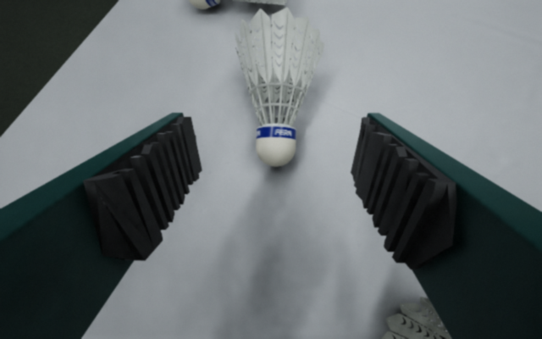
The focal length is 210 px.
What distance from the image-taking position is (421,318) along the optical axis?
0.113m

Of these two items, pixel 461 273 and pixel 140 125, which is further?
pixel 140 125

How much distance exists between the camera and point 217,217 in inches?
5.50

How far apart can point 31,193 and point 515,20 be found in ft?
0.979

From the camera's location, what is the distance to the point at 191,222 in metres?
0.139

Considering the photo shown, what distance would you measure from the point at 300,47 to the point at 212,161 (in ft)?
0.299

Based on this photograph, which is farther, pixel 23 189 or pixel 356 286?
pixel 23 189

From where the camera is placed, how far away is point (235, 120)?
15.6 cm

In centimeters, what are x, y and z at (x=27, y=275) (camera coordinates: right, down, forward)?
(-3.4, 1.5, 2.9)

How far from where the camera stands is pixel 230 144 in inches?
5.97

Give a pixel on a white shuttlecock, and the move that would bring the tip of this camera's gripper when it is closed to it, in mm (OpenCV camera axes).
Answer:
(273, 152), offset (1, -1, 44)

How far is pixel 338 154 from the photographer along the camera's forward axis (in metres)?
0.147

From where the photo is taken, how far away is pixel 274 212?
139 mm

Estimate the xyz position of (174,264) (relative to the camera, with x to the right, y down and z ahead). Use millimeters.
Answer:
(-62, 61, 133)

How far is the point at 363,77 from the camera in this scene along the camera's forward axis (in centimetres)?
16.1

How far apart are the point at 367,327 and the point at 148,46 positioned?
0.850ft

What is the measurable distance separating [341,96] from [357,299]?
0.138 meters

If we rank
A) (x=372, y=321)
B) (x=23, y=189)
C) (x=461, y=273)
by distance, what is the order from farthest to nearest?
1. (x=23, y=189)
2. (x=372, y=321)
3. (x=461, y=273)
